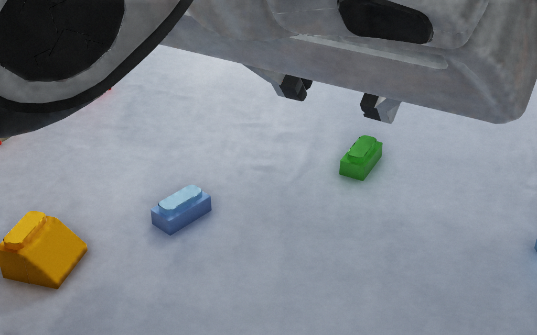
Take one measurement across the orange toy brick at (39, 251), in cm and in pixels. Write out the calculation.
Physical size ≈ 3.7 cm
Opposite edges: (17, 281), (62, 222)
Size in the image = √((62 − 17)² + (281 − 222)²) = 74 px
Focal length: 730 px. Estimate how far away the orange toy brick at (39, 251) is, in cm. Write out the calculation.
Depth = focal length × physical size ÷ size in the image = 730 × 3.7 ÷ 74 = 36.5 cm
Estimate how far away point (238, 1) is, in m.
0.247
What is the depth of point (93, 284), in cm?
36.5
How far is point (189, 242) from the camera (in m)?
0.392
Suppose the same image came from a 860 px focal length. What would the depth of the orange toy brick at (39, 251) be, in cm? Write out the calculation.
Depth = focal length × physical size ÷ size in the image = 860 × 3.7 ÷ 74 = 43.0 cm
